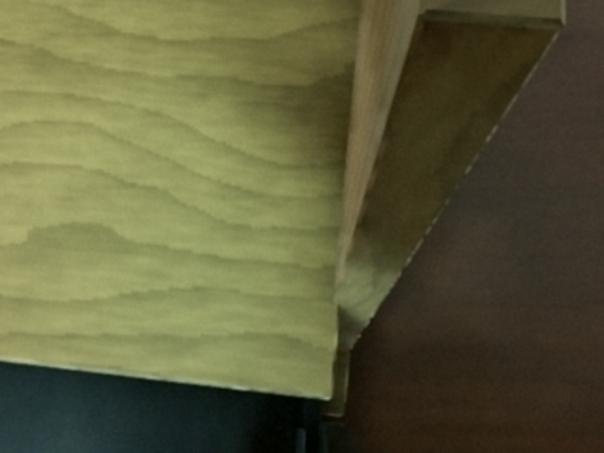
Question: Need to know the nearer one: the spot at x=430, y=325 or the spot at x=341, y=95.
Answer: The spot at x=341, y=95

Question: How far back from the lens is the spot at x=435, y=198?
Answer: 4.2 cm

Question: Need depth of the spot at x=267, y=267 from the camera.
Answer: 7.8 cm

Question: So how far away from us is the spot at x=176, y=324 in this picture?
Answer: 7.5 cm

Question: Camera distance of the spot at x=589, y=426?
Answer: 12.0 cm

Question: I need the actual distance from the spot at x=435, y=198 to the spot at x=253, y=218, not the on-screen one.
Answer: 4.1 cm

Question: Please report the distance between the lens and the spot at x=253, y=218.
Answer: 8.0 cm

